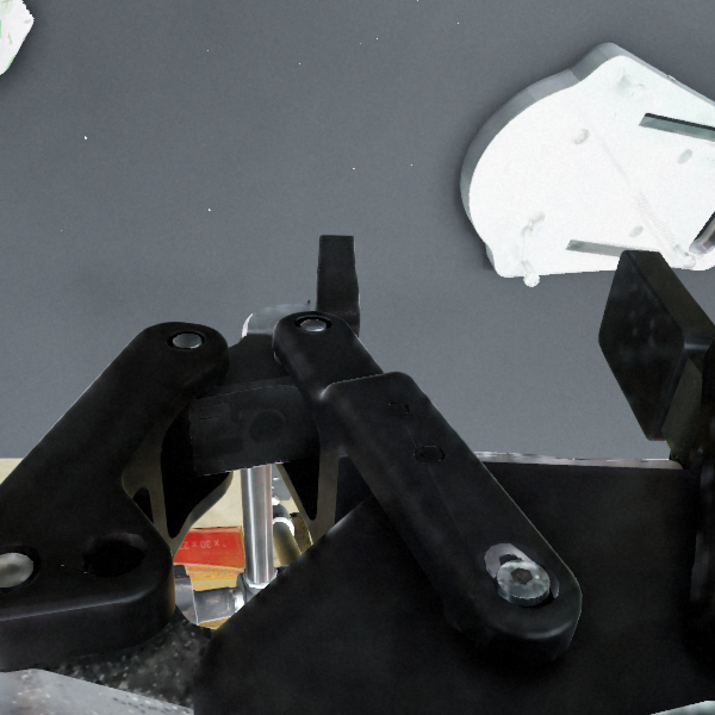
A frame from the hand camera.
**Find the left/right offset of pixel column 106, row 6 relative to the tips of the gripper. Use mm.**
171 millimeters to the left

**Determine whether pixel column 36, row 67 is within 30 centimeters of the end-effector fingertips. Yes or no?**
no

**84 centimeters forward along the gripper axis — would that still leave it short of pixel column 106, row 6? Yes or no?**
no

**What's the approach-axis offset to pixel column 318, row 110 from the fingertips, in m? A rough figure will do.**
0.42 meters

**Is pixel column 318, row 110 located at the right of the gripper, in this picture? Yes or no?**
no

